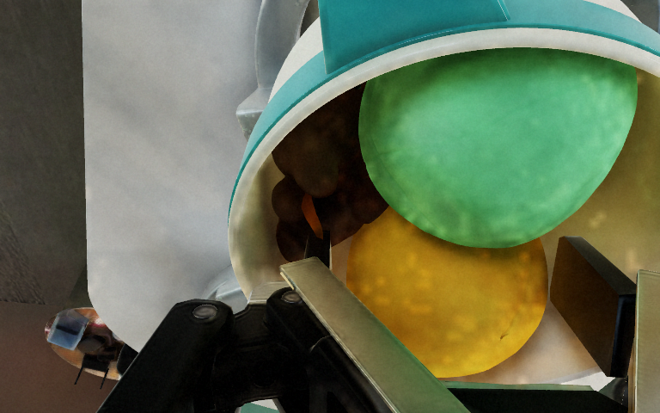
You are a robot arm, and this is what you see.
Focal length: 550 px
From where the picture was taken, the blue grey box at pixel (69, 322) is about 177.5 centimetres away.
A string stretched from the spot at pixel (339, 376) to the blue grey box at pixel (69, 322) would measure 191.6 centimetres.
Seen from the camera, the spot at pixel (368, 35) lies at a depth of 10.3 centimetres.
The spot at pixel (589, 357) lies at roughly 16.6 centimetres from the camera.
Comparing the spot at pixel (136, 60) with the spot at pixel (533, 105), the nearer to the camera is the spot at pixel (533, 105).
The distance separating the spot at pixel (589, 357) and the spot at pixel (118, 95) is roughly 18.8 centimetres.
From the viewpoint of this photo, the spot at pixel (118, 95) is 21.0 centimetres away.
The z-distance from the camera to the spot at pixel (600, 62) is 10.7 centimetres.
